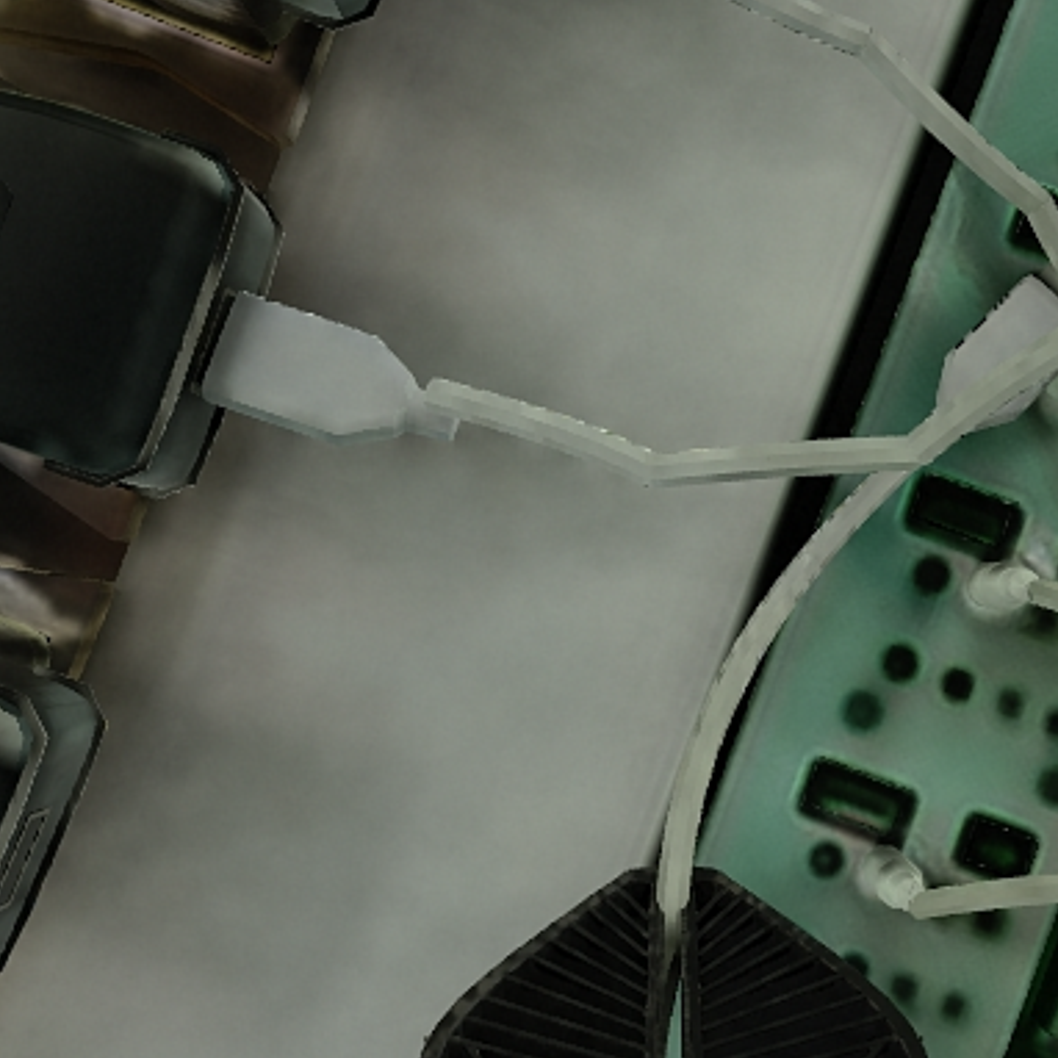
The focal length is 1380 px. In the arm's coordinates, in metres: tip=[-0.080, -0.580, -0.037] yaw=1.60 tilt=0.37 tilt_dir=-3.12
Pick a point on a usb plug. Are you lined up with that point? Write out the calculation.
Usb plug: pixel (319, 361)
Where the gripper would land: (671, 889)
Gap right in the image ~ -0.045 m
Gap up in the image ~ 0.075 m
Image right, in the arm's axes = (cos(yaw), sin(yaw)) = (cos(1.60), sin(1.60)) = (-0.029, 1.000)
Image up, in the arm's axes = (-sin(yaw), cos(yaw)) = (-1.000, -0.029)
Move = gap right * image right + gap up * image up = -0.045 * (-0.029, 1.000) + 0.075 * (-1.000, -0.029) = (-0.074, -0.047) m
Goal = tip + move = (-0.080, -0.580) + (-0.074, -0.047) = (-0.154, -0.627) m
Length of the move = sqrt((-0.074)**2 + (-0.047)**2) = 0.088 m
Lined up (within 0.02 m)? 0.088 >= 0.02, so no
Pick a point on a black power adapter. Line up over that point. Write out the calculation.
Black power adapter: pixel (29, 311)
Where the gripper would land: (671, 889)
Gap right in the image ~ -0.077 m
Gap up in the image ~ 0.079 m
Image right, in the arm's axes = (cos(yaw), sin(yaw)) = (cos(1.60), sin(1.60)) = (-0.029, 1.000)
Image up, in the arm's axes = (-sin(yaw), cos(yaw)) = (-1.000, -0.029)
Move = gap right * image right + gap up * image up = -0.077 * (-0.029, 1.000) + 0.079 * (-1.000, -0.029) = (-0.077, -0.079) m
Goal = tip + move = (-0.080, -0.580) + (-0.077, -0.079) = (-0.157, -0.659) m
Length of the move = sqrt((-0.077)**2 + (-0.079)**2) = 0.110 m
Lined up before moving (within 0.02 m)? 0.110 >= 0.02, so no
